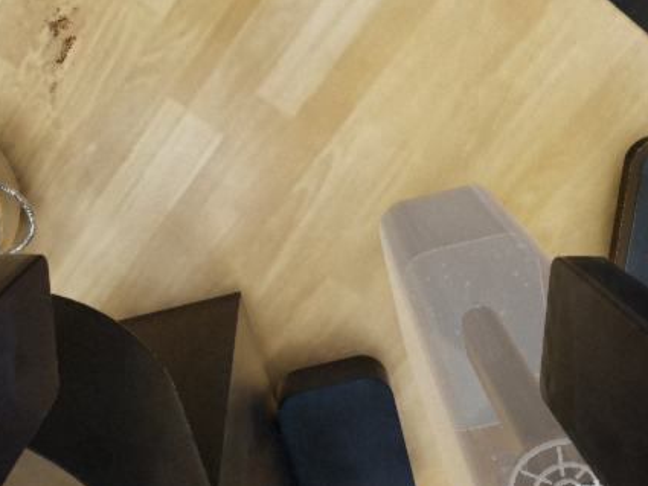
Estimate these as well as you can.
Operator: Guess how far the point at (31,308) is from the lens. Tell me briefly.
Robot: From where the picture was taken, the point at (31,308) is about 9 centimetres away.
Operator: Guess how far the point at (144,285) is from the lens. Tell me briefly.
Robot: From where the picture was taken, the point at (144,285) is about 46 centimetres away.
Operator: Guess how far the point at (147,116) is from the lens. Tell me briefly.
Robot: From where the picture was taken, the point at (147,116) is about 42 centimetres away.
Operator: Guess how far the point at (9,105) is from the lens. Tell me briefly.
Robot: From where the picture was taken, the point at (9,105) is about 42 centimetres away.
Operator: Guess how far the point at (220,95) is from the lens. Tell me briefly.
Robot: From where the picture was taken, the point at (220,95) is about 42 centimetres away.
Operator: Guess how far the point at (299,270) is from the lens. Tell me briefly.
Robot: From where the picture was taken, the point at (299,270) is about 47 centimetres away.
